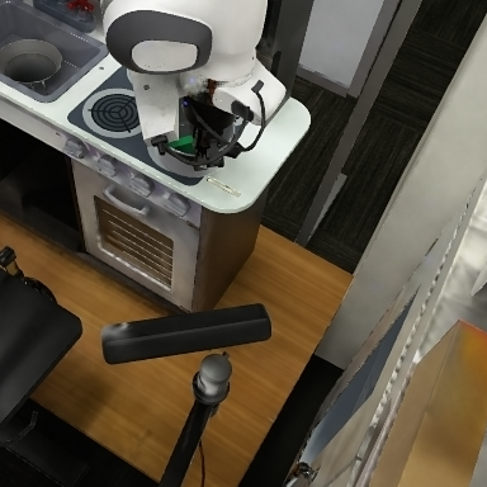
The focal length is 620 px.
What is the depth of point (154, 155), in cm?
103.5
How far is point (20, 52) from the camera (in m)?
1.222
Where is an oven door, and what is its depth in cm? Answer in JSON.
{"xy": [159, 265], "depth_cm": 129.1}
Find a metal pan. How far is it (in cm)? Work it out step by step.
Location: (28, 66)
Edges: (2, 47), (55, 74)
Size in the image = √((55 - 2)² + (74 - 47)²) = 59 px
Physical size ≈ 11.1 cm
Depth = focal length · physical size / size in the image = 620 · 11.1 / 59 = 116.6 cm
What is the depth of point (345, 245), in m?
2.033
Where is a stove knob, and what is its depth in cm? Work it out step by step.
Location: (76, 145)
Edges: (65, 142), (87, 153)
Size in the image = √((87 - 65)² + (153 - 142)²) = 25 px
Physical size ≈ 4.1 cm
Depth = focal length · physical size / size in the image = 620 · 4.1 / 25 = 101.7 cm
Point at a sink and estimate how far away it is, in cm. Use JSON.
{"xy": [75, 48], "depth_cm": 119.2}
